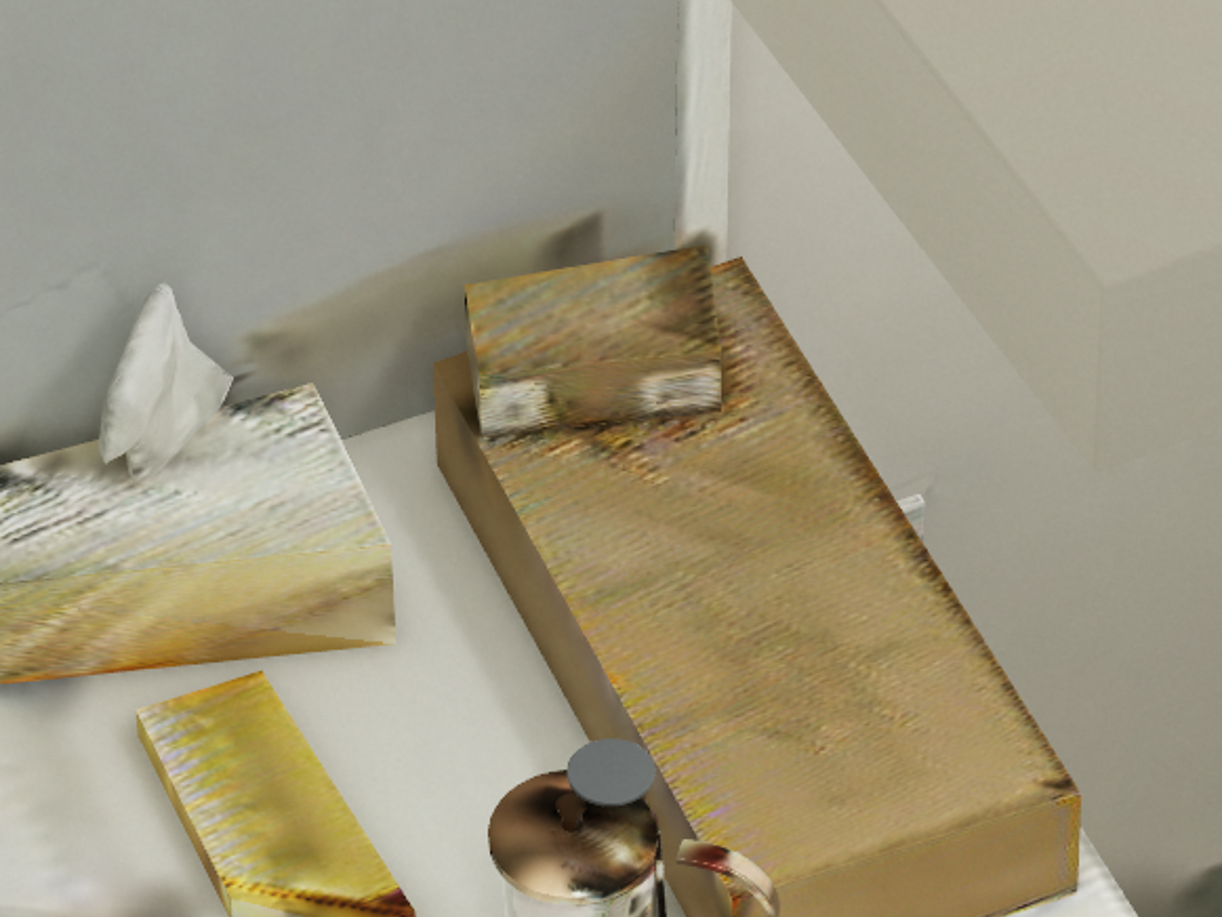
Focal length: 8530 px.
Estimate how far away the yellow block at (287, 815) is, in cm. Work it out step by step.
Actual size ≈ 8.2 cm
Edge pixels: (205, 868), (334, 786)
Apparent size = √((334 - 205)² + (868 - 786)²) = 153 px
Distance = focal length · actual size / apparent size = 8530 · 8.2 / 153 = 457.2 cm
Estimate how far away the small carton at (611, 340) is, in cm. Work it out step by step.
Actual size ≈ 13.4 cm
Edge pixels: (469, 359), (716, 327)
Apparent size = √((716 - 469)² + (359 - 327)²) = 249 px
Distance = focal length · actual size / apparent size = 8530 · 13.4 / 249 = 459.0 cm
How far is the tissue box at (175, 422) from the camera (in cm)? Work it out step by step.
Actual size ≈ 21.3 cm
Edge pixels: (162, 284), (200, 664)
Apparent size = √((200 - 162)² + (664 - 284)²) = 382 px
Distance = focal length · actual size / apparent size = 8530 · 21.3 / 382 = 475.6 cm
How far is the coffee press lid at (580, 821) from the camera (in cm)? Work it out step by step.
Actual size ≈ 8.3 cm
Edge pixels: (488, 824), (653, 819)
Apparent size = √((653 - 488)² + (824 - 819)²) = 165 px
Distance = focal length · actual size / apparent size = 8530 · 8.3 / 165 = 429.1 cm
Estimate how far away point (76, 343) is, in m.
4.523
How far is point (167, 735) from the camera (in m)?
4.490
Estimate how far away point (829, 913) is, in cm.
438.1
